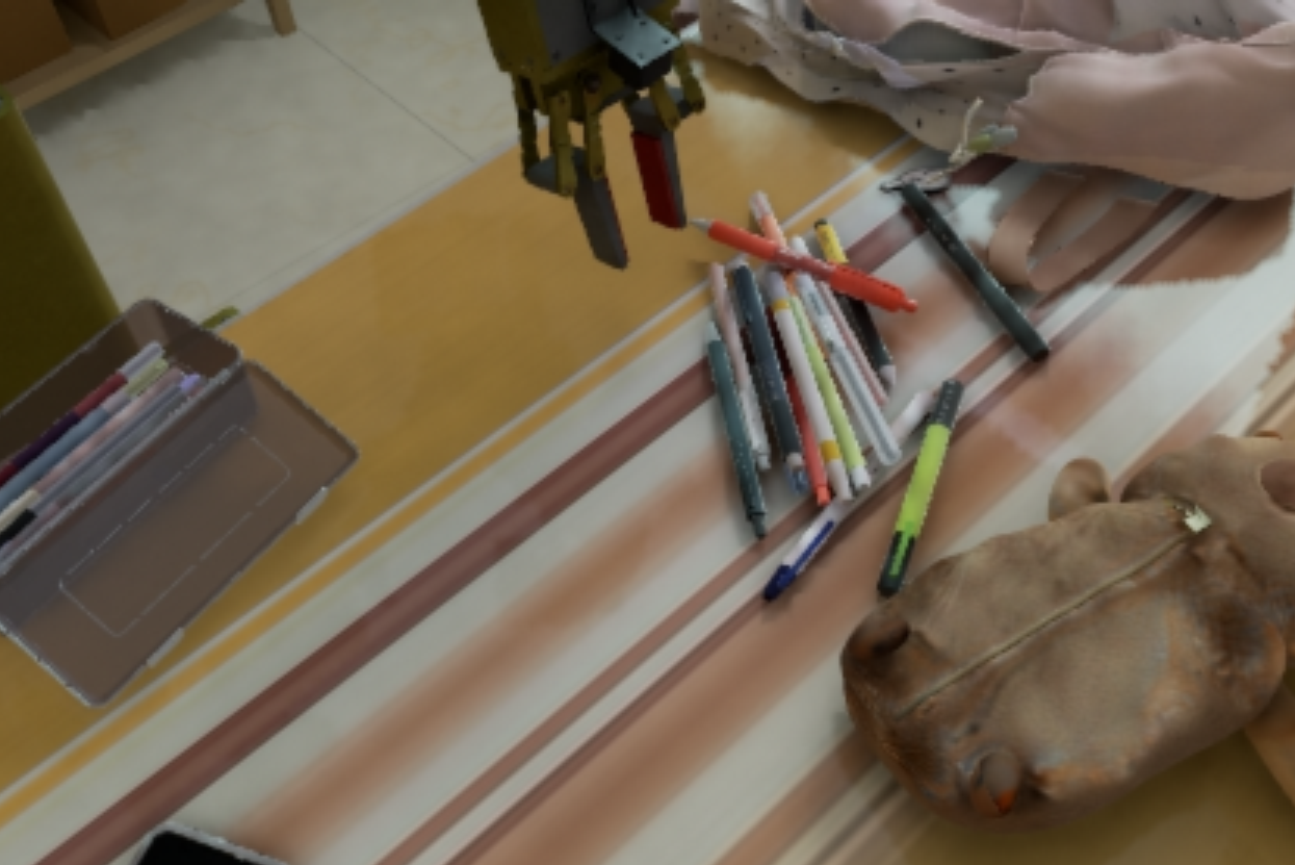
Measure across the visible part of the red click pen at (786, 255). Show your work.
Real size ≈ 14.4 cm
Opposite edges: (693, 218), (917, 308)
Apparent size = √((917 - 693)² + (308 - 218)²) = 241 px
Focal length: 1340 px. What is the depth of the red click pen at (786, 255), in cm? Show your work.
Distance = focal length · real size / apparent size = 1340 · 14.4 / 241 = 80.1 cm
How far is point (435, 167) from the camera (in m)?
2.068
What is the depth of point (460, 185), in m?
0.860
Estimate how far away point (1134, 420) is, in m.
0.691
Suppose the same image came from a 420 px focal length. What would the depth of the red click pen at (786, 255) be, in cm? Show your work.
Distance = focal length · real size / apparent size = 420 · 14.4 / 241 = 25.1 cm
